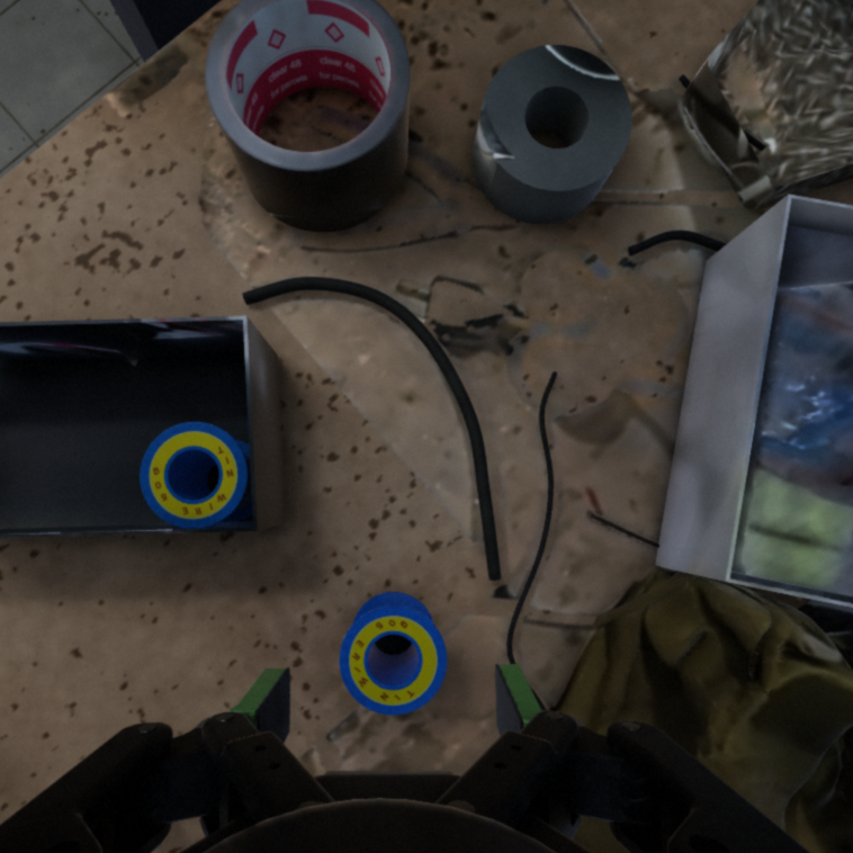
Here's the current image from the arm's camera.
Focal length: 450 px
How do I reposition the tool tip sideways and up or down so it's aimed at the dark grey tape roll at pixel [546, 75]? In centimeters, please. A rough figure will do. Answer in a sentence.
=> The end effector points straight at the dark grey tape roll at pixel [546, 75] after shifting 8 centimetres right and 30 centimetres up.
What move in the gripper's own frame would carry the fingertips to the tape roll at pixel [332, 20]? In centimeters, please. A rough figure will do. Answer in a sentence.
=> In the end effector's own frame, reaching the tape roll at pixel [332, 20] takes a move of 3 centimetres left, 32 centimetres up and 3 centimetres forward.
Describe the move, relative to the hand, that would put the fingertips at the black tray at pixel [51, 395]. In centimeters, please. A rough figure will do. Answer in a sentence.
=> For the tool tip to get to the black tray, move it 19 centimetres left, 14 centimetres up and 7 centimetres forward.
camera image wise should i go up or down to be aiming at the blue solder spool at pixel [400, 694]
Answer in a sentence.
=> For the jaws to point directly at the blue solder spool at pixel [400, 694], the camera frame direction is down.
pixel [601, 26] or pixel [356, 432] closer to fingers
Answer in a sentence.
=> Between pixel [601, 26] and pixel [356, 432], my fingertips are closest to pixel [356, 432].
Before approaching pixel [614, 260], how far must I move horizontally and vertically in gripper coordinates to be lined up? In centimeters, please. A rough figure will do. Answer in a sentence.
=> To line the gripper up with pixel [614, 260] in its own frame, it should move 13 centimetres right and 22 centimetres up.
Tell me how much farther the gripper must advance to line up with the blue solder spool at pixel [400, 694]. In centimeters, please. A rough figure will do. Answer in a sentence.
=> Depth-wise, along the approach, the blue solder spool at pixel [400, 694] lies in front of the fingers by 3 centimetres.
